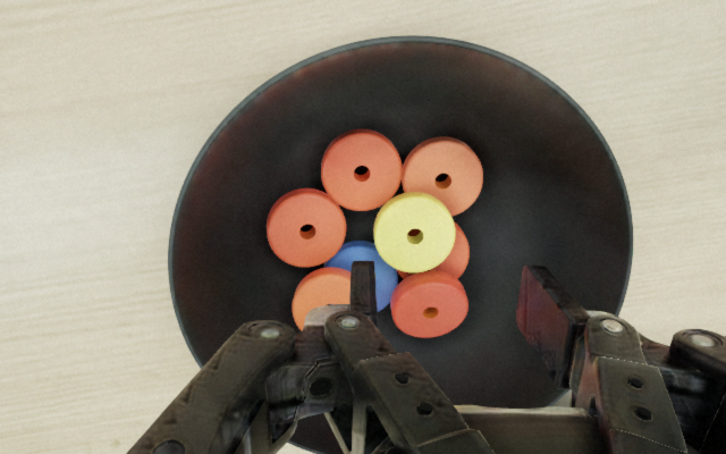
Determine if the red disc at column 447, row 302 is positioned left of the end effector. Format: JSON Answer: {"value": false}
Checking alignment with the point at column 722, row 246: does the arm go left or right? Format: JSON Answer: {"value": "right"}
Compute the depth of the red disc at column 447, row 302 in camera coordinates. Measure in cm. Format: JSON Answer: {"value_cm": 24.0}
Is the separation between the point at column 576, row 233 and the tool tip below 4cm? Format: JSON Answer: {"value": false}
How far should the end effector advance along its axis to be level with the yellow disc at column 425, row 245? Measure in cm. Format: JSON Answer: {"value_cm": 5.9}
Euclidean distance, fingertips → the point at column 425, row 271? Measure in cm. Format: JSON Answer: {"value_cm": 6.7}
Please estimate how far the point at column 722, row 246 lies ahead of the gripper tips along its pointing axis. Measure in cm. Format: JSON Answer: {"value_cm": 8.7}
